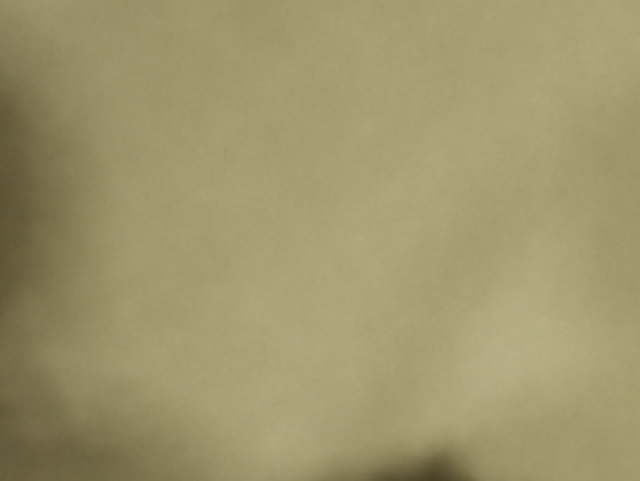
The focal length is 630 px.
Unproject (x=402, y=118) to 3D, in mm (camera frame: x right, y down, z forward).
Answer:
(12, -18, 91)

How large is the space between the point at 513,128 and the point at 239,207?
4.5 centimetres

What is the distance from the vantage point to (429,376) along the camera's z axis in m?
0.10

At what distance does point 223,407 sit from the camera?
0.272ft

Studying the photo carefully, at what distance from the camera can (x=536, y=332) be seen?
102mm

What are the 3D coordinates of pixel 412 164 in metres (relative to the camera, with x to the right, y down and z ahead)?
(0.013, -0.011, 0.092)

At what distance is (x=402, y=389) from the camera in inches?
3.67

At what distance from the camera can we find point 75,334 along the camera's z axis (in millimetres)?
75

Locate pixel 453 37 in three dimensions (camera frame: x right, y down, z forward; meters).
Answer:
(0.019, -0.030, 0.094)

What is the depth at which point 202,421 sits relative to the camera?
82mm

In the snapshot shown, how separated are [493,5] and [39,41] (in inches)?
2.56

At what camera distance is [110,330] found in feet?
0.25

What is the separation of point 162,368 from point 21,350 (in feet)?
0.06

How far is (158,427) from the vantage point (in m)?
0.08

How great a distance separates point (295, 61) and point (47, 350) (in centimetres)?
4.9

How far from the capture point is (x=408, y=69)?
9.1cm
